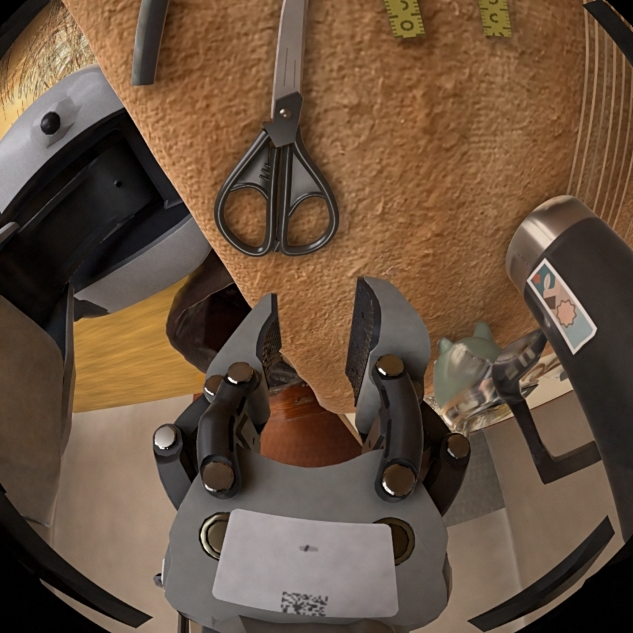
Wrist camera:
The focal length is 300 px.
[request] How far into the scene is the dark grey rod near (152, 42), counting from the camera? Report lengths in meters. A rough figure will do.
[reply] Roughly 0.07 meters from the viewpoint.
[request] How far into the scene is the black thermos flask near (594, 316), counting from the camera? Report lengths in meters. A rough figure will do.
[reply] Roughly 0.11 meters from the viewpoint.
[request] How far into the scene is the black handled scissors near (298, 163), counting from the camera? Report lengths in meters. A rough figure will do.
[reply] Roughly 0.13 meters from the viewpoint.
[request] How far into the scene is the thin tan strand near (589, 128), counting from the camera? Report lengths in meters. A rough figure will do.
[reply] Roughly 0.11 meters from the viewpoint.
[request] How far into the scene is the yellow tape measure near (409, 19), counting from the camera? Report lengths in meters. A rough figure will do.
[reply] Roughly 0.08 meters from the viewpoint.
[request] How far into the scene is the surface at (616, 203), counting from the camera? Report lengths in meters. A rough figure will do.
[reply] Roughly 0.15 meters from the viewpoint.
